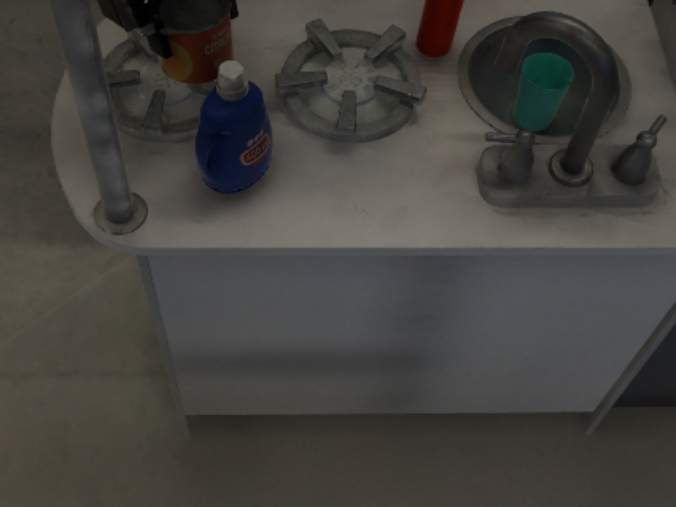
Operator: Depth of the red ketchup bottle near x=439, y=18 from the viewer (m)?
Robot: 0.85
Operator: Report the depth value at the spot at pixel x=643, y=402. (in m)
Robot: 1.12
Operator: How far does the camera sit from the faucet handle near x=641, y=153 (m)?
Robot: 0.78
Operator: Say the depth of the blue detergent bottle near x=228, y=129. (in m)
Robot: 0.72
Operator: Compare the depth of the spot at pixel x=495, y=107 and the metal can near x=207, y=46. Which is farther?
Robot: spot at pixel x=495, y=107
